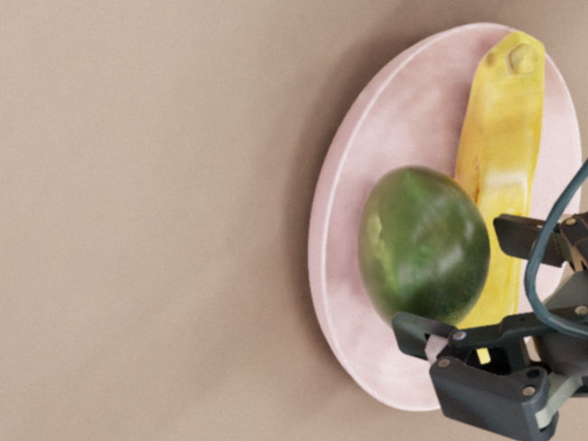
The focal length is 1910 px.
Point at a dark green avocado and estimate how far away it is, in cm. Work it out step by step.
Position in the image: (412, 208)
Endpoints: (356, 249), (489, 242)
Apparent size = √((489 - 356)² + (249 - 242)²) = 133 px
Physical size ≈ 6.4 cm
Depth = focal length · physical size / apparent size = 1910 · 6.4 / 133 = 91.9 cm
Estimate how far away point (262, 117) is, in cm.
87.9
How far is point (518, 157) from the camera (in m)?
0.966
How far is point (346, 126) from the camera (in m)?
0.891
